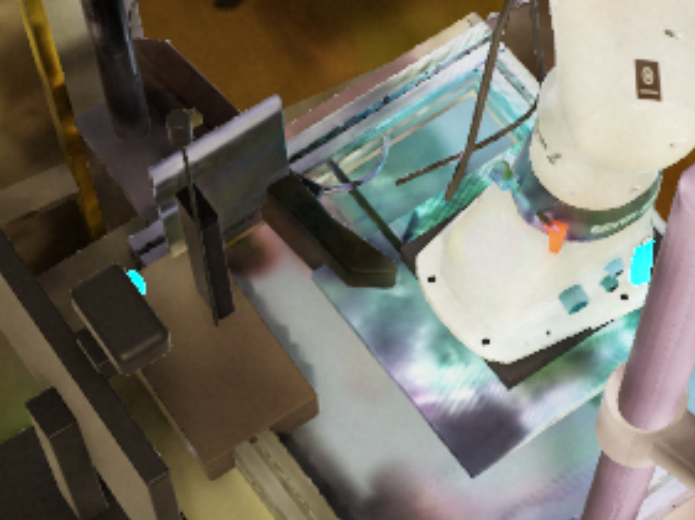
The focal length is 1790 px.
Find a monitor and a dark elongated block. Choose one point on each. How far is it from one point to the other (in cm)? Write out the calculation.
Monitor: pixel (63, 503), depth: about 160.7 cm
Dark elongated block: pixel (283, 204), depth: about 165.0 cm
Difference in the image plane: about 33.8 cm
Depth difference = 165.0 - 160.7 = 4.3 cm
Straight-line distance = sqrt(difference in the image plane^2 + depth difference^2) = sqrt(33.8^2 + 4.3^2) = 34.1 cm
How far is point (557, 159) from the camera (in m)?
1.46
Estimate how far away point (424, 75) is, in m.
1.75
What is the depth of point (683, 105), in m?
1.27
